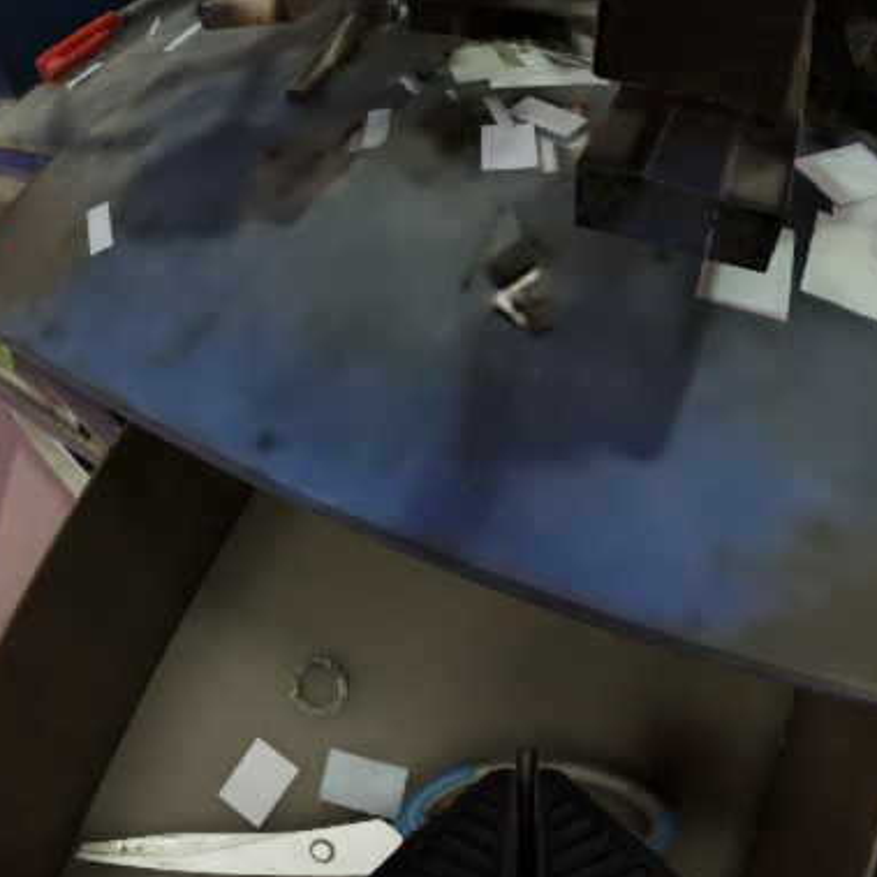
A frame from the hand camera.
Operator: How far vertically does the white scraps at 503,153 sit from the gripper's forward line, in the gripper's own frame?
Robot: I'd say 125 millimeters up.
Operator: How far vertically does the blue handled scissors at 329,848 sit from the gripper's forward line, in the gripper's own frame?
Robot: I'd say 74 millimeters down.
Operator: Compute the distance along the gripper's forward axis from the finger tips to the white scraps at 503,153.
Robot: Around 66 millimeters forward.
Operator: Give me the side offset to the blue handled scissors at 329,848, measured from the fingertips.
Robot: Close to 62 millimeters left.
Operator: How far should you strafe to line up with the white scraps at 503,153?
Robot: Around 6 millimeters left.
